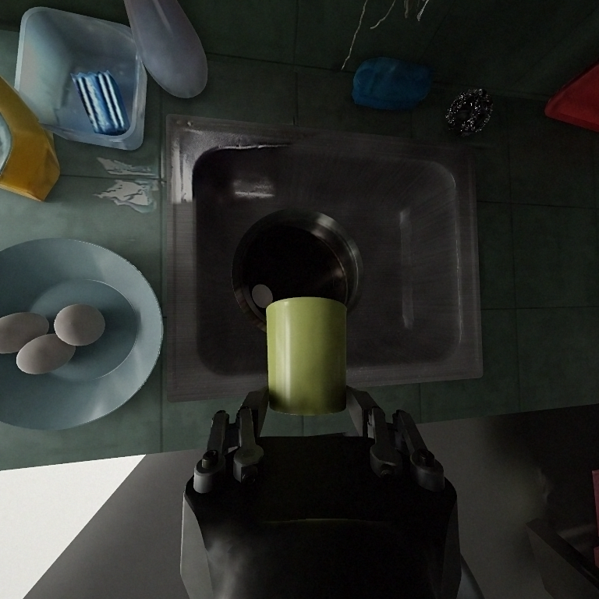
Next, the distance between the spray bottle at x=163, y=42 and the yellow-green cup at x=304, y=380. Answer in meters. 0.416 m
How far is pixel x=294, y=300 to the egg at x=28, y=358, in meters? 0.317 m
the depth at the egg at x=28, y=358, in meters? 0.214 m
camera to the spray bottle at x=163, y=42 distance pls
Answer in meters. 0.227 m
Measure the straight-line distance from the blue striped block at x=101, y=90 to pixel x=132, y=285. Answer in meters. 0.267 m
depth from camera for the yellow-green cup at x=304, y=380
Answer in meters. 0.138 m
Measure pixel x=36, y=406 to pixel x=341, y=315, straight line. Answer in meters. 0.388 m
